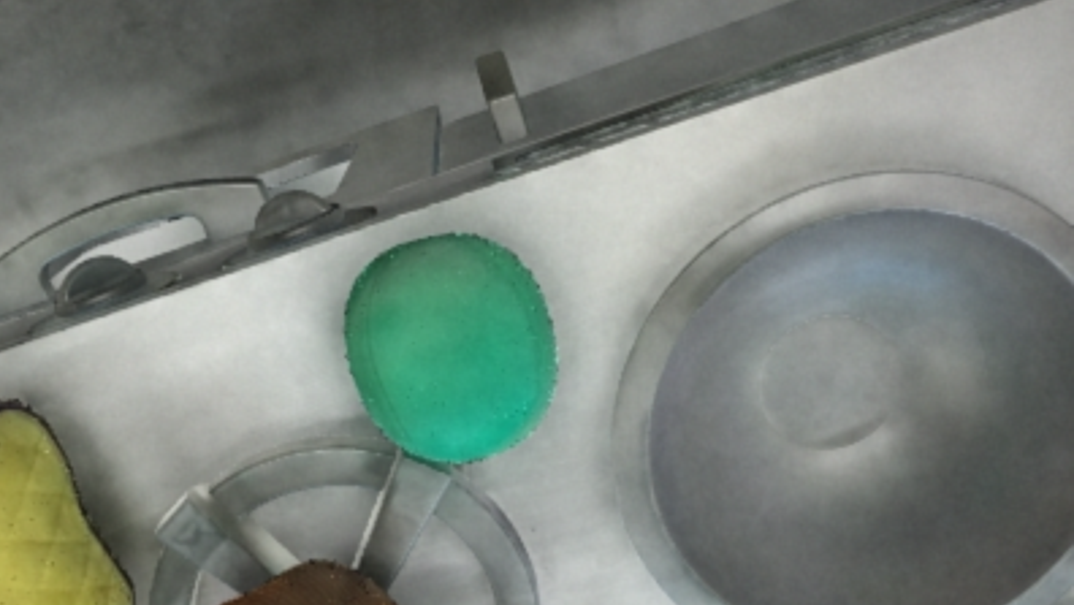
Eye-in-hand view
Between the toy sink bowl at x=844, y=337 and the green plushie at x=475, y=340, the greater distance from the camera belongs to the toy sink bowl.
From where the picture was taken, the yellow plushie at x=20, y=554 is about 42.3 cm away.
To fit around the green plushie at x=475, y=340, the fingers should spread 6.0 cm.
